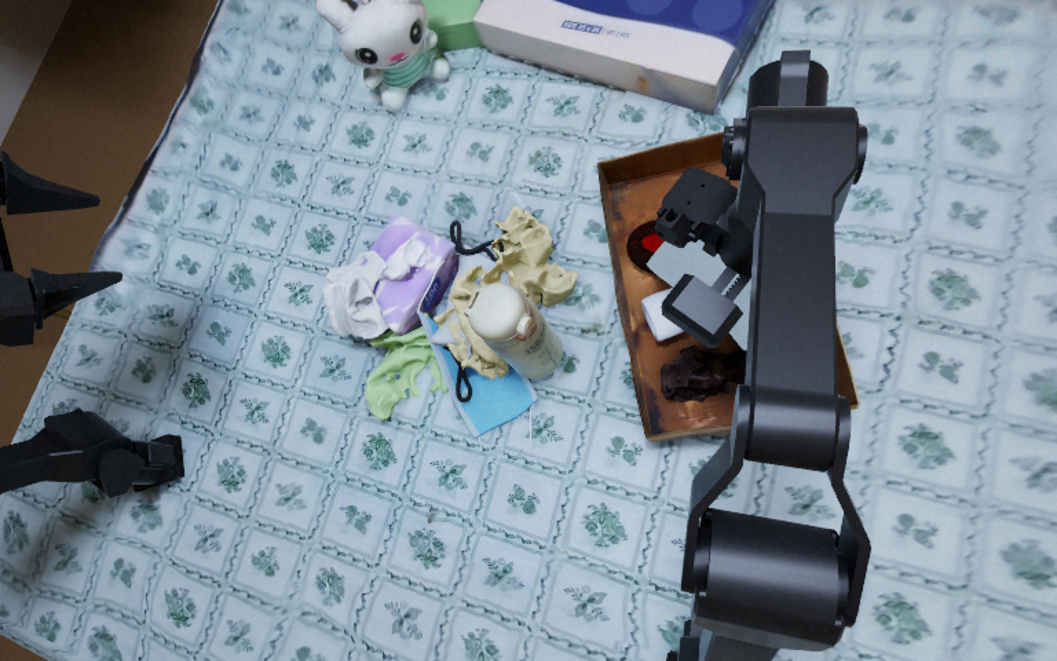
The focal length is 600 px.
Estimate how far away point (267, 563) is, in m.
0.765
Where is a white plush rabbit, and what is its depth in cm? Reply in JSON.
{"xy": [381, 39], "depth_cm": 78.2}
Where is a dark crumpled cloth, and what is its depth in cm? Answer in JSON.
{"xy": [702, 371], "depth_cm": 64.9}
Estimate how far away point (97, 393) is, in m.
0.898
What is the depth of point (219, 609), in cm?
76.5
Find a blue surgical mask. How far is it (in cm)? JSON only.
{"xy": [516, 390], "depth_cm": 74.2}
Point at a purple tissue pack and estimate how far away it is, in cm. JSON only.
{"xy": [401, 295], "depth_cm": 74.6}
